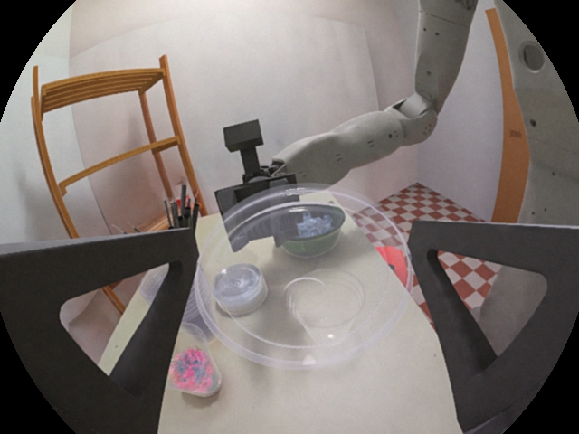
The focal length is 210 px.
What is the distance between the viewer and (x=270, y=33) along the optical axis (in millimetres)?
1155

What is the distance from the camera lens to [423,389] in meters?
0.155

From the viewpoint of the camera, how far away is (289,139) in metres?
1.534

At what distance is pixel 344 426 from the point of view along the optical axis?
145mm

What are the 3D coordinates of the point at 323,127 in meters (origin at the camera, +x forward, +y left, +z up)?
(1.635, -0.285, 0.755)

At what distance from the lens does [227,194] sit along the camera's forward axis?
21.3 cm

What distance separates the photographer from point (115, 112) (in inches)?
34.76

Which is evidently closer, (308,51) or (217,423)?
(217,423)

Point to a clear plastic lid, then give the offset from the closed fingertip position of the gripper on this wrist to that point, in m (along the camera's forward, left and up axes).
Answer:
(278, 275), offset (0.007, 0.011, -0.015)

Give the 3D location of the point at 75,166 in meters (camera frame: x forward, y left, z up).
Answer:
(0.788, 1.328, 0.312)

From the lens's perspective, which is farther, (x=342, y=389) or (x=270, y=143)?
(x=270, y=143)

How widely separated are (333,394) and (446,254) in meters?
1.585

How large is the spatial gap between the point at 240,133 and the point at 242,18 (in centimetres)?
160.4

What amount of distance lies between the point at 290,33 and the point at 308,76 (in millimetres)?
407

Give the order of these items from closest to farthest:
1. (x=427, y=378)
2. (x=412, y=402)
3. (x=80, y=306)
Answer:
(x=412, y=402)
(x=427, y=378)
(x=80, y=306)

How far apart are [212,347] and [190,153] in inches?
49.68

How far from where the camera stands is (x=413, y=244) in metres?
0.073

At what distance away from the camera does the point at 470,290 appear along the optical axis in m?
0.925
